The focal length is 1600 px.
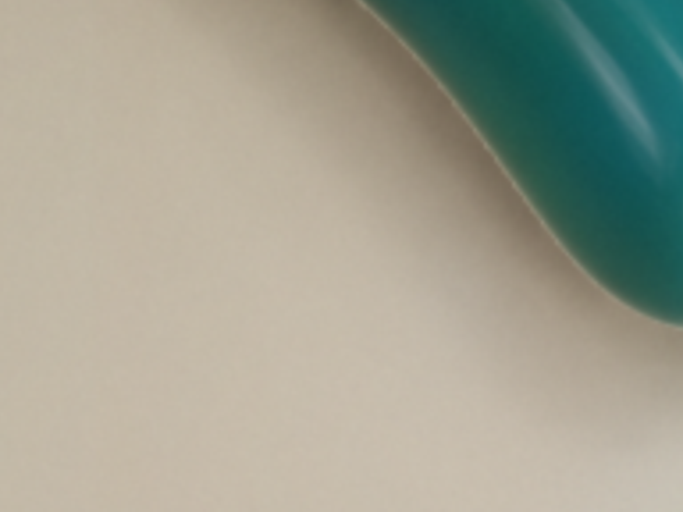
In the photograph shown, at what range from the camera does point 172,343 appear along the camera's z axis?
0.436ft

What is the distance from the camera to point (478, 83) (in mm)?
123

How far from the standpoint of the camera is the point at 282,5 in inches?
5.65

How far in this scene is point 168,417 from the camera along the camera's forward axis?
0.429 feet

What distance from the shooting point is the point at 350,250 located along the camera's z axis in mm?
135

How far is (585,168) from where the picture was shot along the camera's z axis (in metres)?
0.116

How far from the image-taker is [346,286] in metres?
0.134

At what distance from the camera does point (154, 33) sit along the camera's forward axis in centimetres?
14.3

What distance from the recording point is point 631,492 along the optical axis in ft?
0.414
